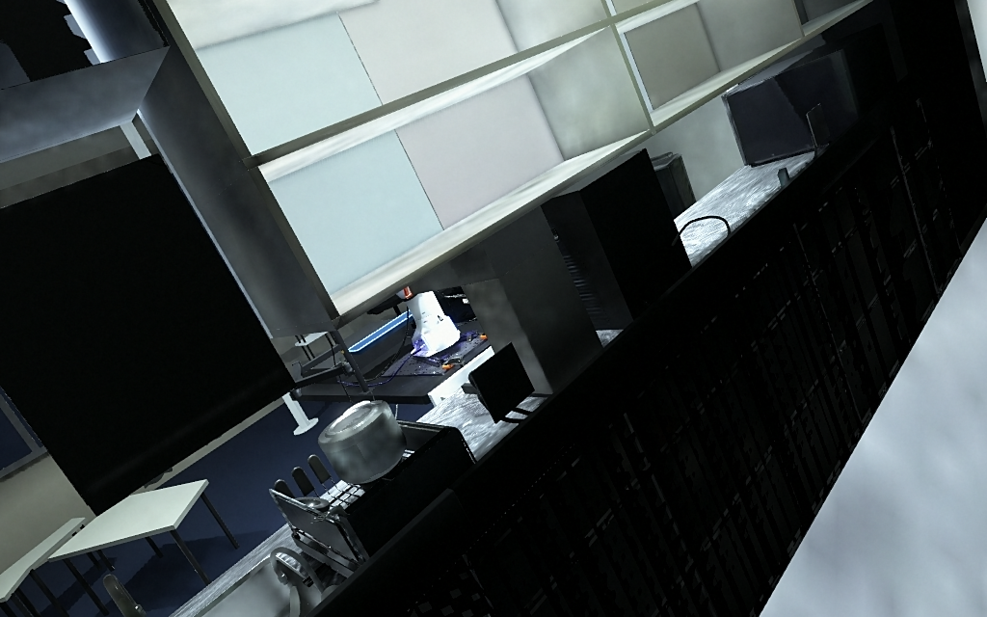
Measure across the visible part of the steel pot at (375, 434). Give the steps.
Actual span ≈ 15.6 cm
Edges: (332, 466), (399, 426)
Span in the image = √((399 − 332)² + (466 − 426)²) = 78 px
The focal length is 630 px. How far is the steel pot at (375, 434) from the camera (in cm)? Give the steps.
Distance = focal length × actual span ÷ span in the image = 630 × 15.6 ÷ 78 = 126.0 cm
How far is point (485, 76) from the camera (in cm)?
128.7
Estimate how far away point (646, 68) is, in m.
2.09
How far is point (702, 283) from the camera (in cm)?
166.2
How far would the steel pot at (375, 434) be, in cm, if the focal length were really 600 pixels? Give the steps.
Distance = focal length × actual span ÷ span in the image = 600 × 15.6 ÷ 78 = 120.0 cm
